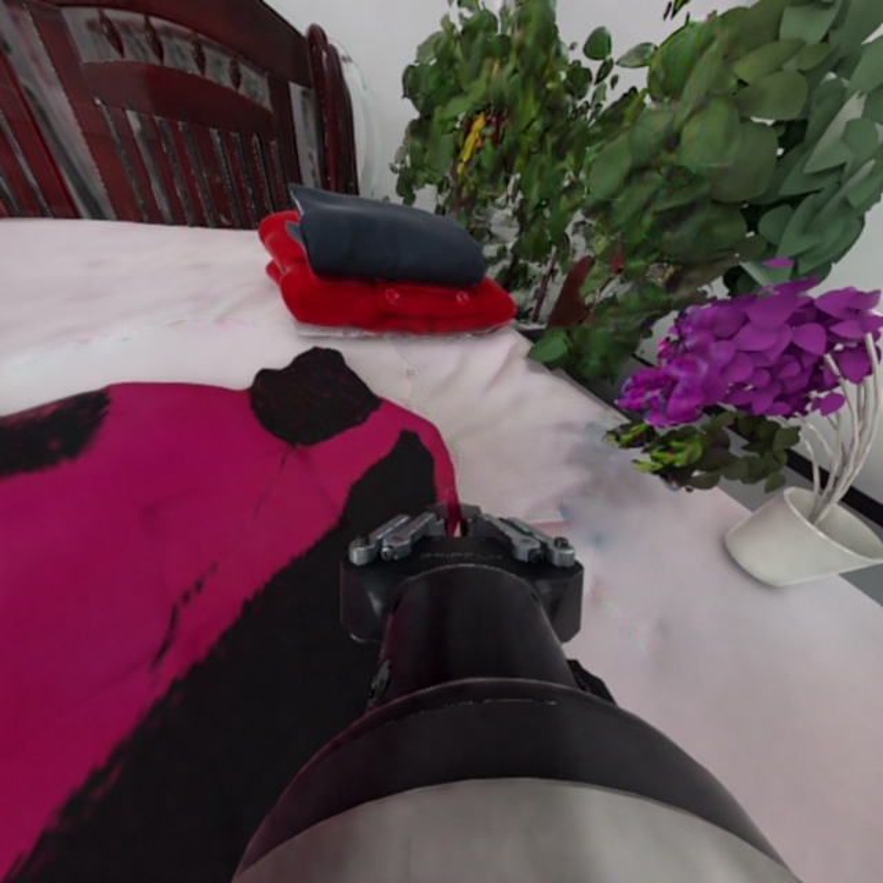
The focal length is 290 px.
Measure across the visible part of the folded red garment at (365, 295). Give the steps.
True size ≈ 40.1 cm
Edge pixels: (269, 263), (483, 335)
Size in pixels = sqrt((483 - 269)^2 + (335 - 263)^2) = 226 px
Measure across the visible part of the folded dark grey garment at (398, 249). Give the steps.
True size ≈ 30.9 cm
Edge pixels: (285, 228), (483, 265)
Size in pixels = sqrt((483 - 285)^2 + (265 - 228)^2) = 201 px
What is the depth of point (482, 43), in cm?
50.1
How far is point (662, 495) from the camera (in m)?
0.401
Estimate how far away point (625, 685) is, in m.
0.233
